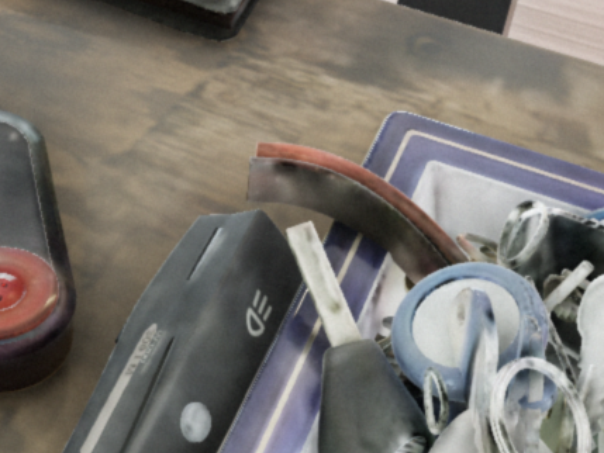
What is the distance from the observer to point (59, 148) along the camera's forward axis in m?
0.359

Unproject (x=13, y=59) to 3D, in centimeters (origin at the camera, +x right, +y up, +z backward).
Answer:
(-10.2, 5.9, -38.8)

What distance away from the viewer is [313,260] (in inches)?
10.96

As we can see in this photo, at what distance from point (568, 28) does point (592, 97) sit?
55.52 inches

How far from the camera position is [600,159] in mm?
380

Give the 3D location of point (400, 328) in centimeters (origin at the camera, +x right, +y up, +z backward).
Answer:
(2.4, -2.5, -26.6)

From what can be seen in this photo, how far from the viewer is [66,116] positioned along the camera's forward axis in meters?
0.370

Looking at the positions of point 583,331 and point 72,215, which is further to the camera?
point 72,215

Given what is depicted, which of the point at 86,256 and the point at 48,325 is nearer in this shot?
the point at 48,325

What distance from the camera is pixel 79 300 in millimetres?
316

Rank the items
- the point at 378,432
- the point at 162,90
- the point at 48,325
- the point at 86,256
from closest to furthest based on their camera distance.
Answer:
the point at 378,432 < the point at 48,325 < the point at 86,256 < the point at 162,90

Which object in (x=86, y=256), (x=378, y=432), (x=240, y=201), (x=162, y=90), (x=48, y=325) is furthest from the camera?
(x=162, y=90)

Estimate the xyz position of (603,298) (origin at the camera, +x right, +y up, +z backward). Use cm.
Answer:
(7.2, -1.7, -26.5)

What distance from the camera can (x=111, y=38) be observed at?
0.402m

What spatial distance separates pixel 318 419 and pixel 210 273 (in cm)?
4.6

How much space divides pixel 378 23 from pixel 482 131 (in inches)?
2.69

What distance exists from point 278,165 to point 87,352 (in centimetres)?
7.4

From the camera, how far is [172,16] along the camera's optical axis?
0.410 m

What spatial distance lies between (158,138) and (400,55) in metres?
0.101

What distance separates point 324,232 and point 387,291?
0.045 metres

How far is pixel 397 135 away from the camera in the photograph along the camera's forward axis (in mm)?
339

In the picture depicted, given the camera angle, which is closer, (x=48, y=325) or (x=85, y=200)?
(x=48, y=325)

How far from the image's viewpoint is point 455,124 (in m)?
0.386
